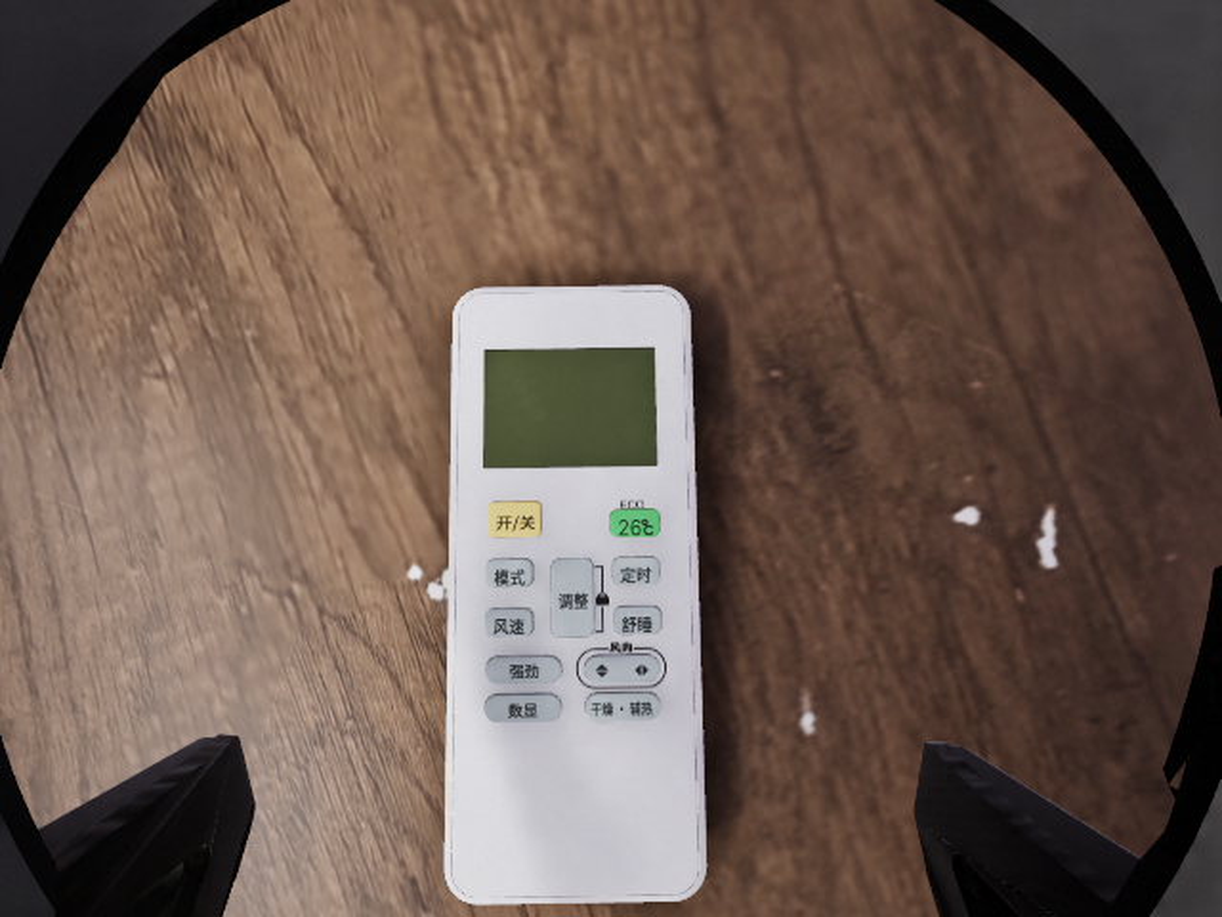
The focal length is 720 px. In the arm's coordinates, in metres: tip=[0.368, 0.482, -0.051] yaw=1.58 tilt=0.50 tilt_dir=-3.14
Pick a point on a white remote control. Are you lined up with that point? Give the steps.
White remote control: pixel (608, 564)
Where the gripper would land: (591, 713)
Gap right in the picture ~ 0.003 m
Gap up in the picture ~ 0.030 m
Picture right, in the arm's axes = (cos(yaw), sin(yaw)) = (cos(1.58), sin(1.58)) = (-0.009, 1.000)
Picture up, in the arm's axes = (-sin(yaw), cos(yaw)) = (-1.000, -0.009)
Move = gap right * picture right + gap up * picture up = 0.003 * (-0.009, 1.000) + 0.030 * (-1.000, -0.009) = (-0.030, 0.003) m
Goal = tip + move = (0.368, 0.482) + (-0.030, 0.003) = (0.338, 0.485) m
Length of the move = sqrt((-0.030)**2 + 0.003**2) = 0.030 m
Lined up (within 0.02 m)? 0.030 >= 0.02, so no
